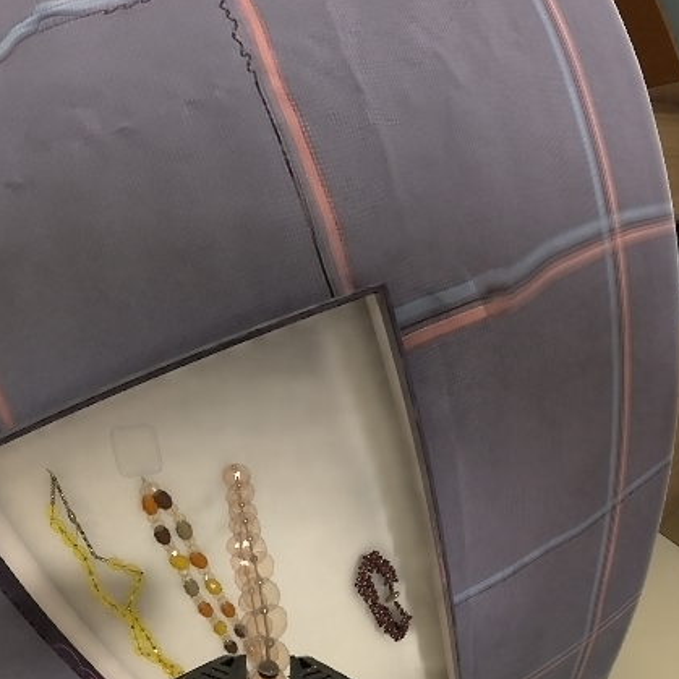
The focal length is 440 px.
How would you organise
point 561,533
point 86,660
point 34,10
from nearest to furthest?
point 34,10 → point 86,660 → point 561,533

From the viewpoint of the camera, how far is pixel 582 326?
0.715 ft

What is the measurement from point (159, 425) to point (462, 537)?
171 mm

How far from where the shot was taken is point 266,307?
0.544 ft

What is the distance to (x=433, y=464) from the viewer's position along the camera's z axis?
202mm

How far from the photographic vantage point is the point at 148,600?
169 mm

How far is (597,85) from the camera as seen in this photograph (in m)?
0.197

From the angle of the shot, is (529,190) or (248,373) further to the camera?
(529,190)

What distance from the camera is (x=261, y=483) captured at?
0.176 meters

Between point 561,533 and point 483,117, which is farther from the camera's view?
point 561,533

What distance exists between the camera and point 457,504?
8.36 inches

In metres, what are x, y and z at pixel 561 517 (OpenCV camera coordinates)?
(0.149, 0.110, 0.244)

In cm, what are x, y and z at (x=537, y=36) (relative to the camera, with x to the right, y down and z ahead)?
(11.1, -16.5, 18.2)

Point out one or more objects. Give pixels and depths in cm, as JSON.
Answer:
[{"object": "dark red bead necklace", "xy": [365, 579], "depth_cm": 19.6}, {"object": "yellow bead necklace", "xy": [158, 657], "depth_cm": 16.8}, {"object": "pale pink bead strand", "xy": [253, 598], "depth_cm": 9.1}]

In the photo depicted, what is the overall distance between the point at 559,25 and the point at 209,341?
0.840 ft

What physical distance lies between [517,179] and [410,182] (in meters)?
0.059

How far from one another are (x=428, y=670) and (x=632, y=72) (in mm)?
426

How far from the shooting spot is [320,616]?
200 millimetres
